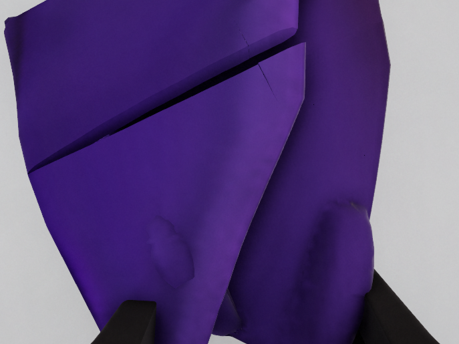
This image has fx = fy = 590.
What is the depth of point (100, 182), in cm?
10.8
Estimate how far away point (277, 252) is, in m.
0.12
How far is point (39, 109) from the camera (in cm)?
12.0
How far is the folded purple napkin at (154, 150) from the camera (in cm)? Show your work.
Physical size ~ 7.0 cm
Edge pixels: (22, 150), (380, 150)
Apparent size = 380 - 22 = 358 px
Distance = focal length * physical size / apparent size = 590 * 7.0 / 358 = 11.5 cm
